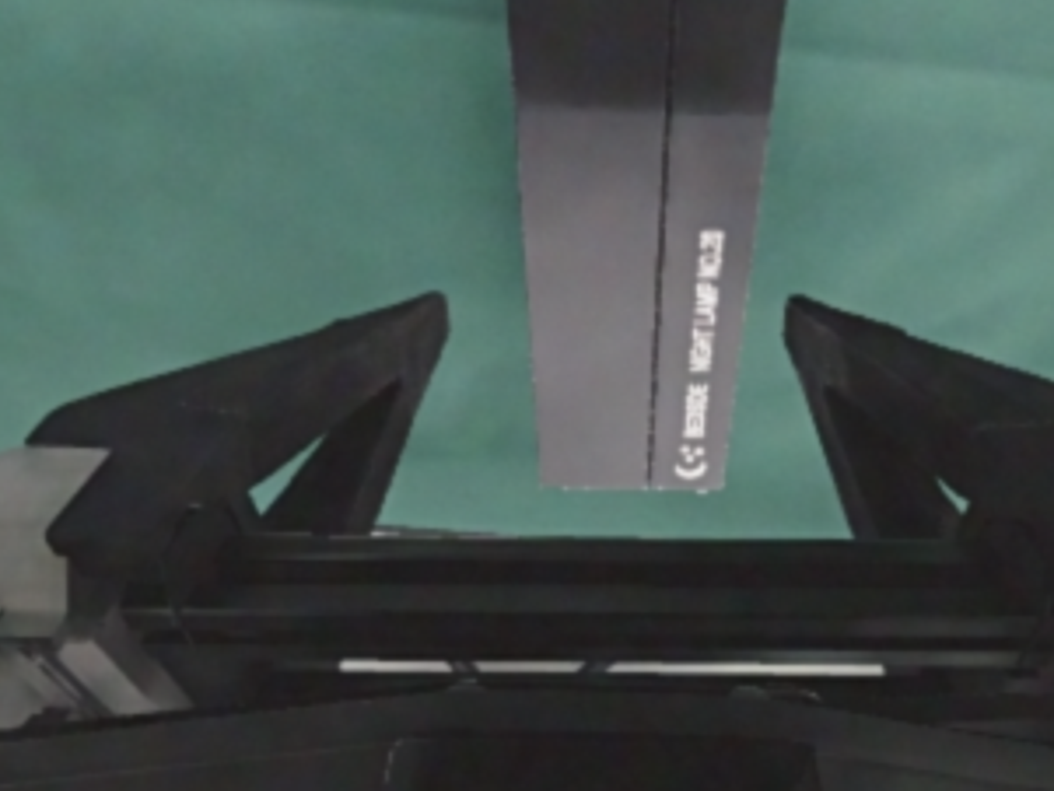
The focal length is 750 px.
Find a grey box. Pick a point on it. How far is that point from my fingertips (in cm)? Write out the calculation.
Where the fingertips would meet: at (614, 300), depth ~ 16.1 cm
Grey box: at (611, 120), depth ~ 15.1 cm
Ahead = object depth - fingertip depth = 15.1 - 16.1 = -1.0 cm
Right of the fingertips ~ -0.1 cm
Down from the fingertips ~ -3.6 cm
Distance = sqrt(ahead**2 + right**2 + down**2) = sqrt((-1.0)**2 + (-0.1)**2 + (-3.6)**2) = 3.7 cm
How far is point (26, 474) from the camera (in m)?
0.09
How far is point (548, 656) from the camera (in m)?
0.09
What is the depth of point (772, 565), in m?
0.09
